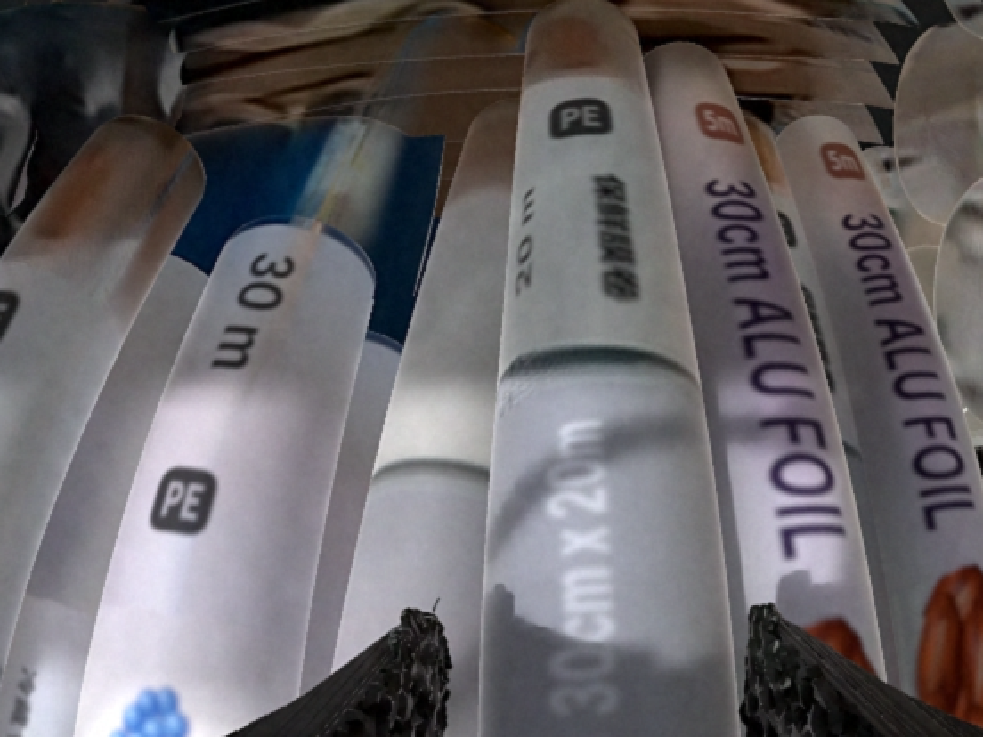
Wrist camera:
Depth-wise, along the approach, the film roll @ x=159, y=627 lies in front of the fingers by 2.1 centimetres.
The axial distance from the jaws to the foil roll @ x=871, y=276 is 11.2 centimetres.
From the hand's current position, the film roll @ x=159, y=627 is to the left.
Measured along the approach axis, the fingertips are short of the grey roll @ x=583, y=342 by 4.3 centimetres.
